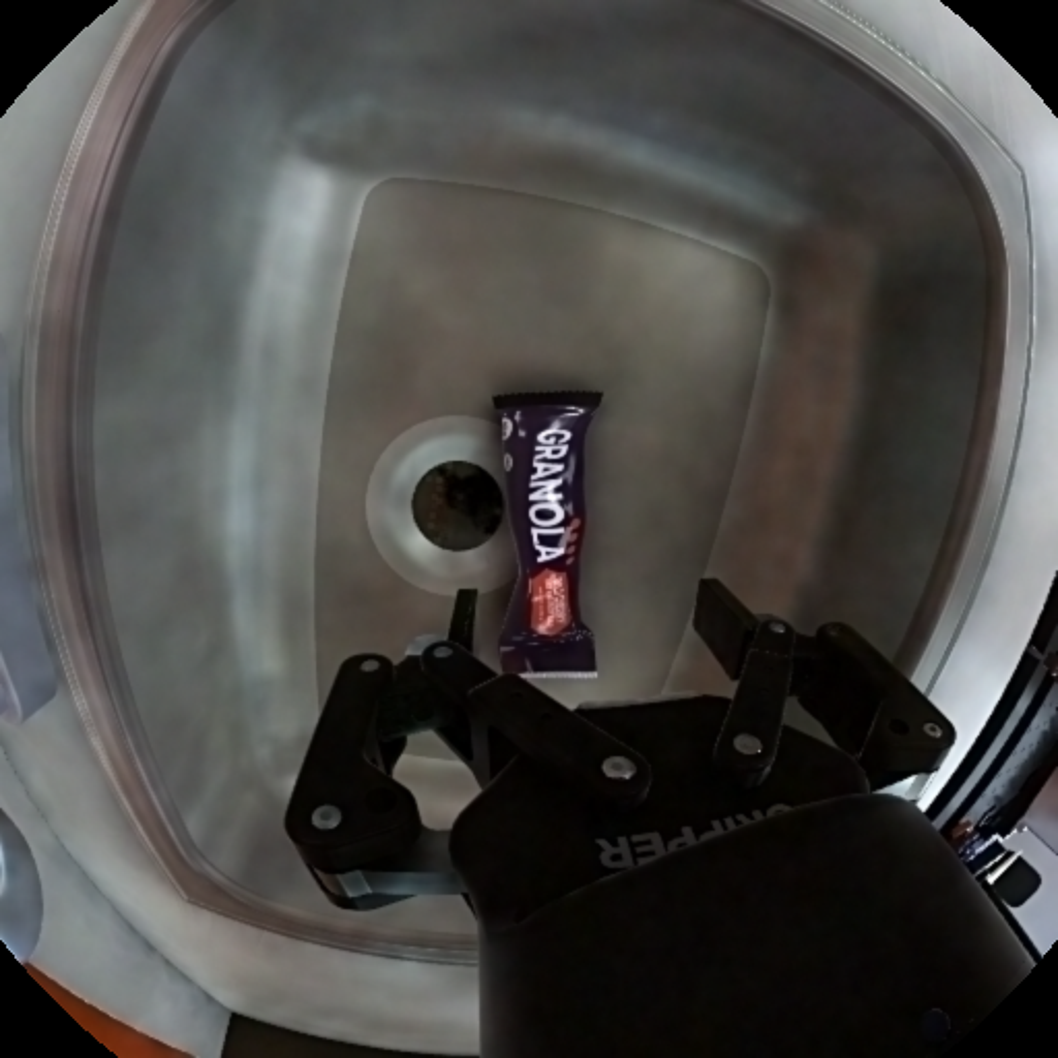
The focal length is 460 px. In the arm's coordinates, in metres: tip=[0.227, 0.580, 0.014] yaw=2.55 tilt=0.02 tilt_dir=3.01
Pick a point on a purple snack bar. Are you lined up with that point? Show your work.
Purple snack bar: at (561, 420)
Where the gripper would land: (569, 556)
Gap right in the picture ≈ -0.004 m
Gap up in the picture ≈ 0.061 m
Picture right, in the arm's axes = (cos(yaw), sin(yaw)) = (cos(2.55), sin(2.55)) = (-0.830, 0.558)
Picture up, in the arm's axes = (-sin(yaw), cos(yaw)) = (-0.558, -0.830)
Move = gap right × picture right + gap up × picture up = -0.004 × (-0.830, 0.558) + 0.061 × (-0.558, -0.830) = (-0.031, -0.053) m
Target = tip + move = (0.227, 0.580) + (-0.031, -0.053) = (0.196, 0.527) m
Distance to move = √((-0.031)² + (-0.053)²) = 0.061 m
Lined up (within 0.02 m)? 0.061 ≥ 0.02, so no
